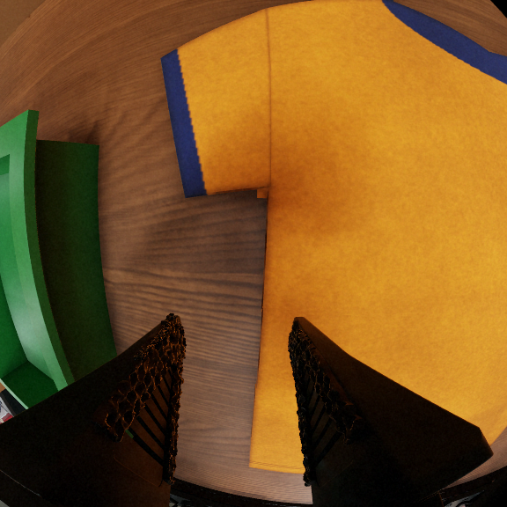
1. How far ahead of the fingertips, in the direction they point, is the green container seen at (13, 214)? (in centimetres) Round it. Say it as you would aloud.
Three centimetres
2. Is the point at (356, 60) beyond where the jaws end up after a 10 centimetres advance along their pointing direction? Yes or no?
No
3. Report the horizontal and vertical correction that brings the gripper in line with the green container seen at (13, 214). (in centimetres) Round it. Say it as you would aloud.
Thirteen centimetres to the left, four centimetres up
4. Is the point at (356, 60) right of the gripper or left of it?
Right
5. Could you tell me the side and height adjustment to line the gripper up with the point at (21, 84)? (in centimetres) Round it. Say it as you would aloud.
Twenty-seven centimetres to the left, eighteen centimetres up
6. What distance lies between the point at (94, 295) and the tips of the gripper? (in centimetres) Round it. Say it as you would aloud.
Fourteen centimetres
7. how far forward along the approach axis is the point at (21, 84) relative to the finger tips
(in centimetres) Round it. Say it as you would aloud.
Seventeen centimetres
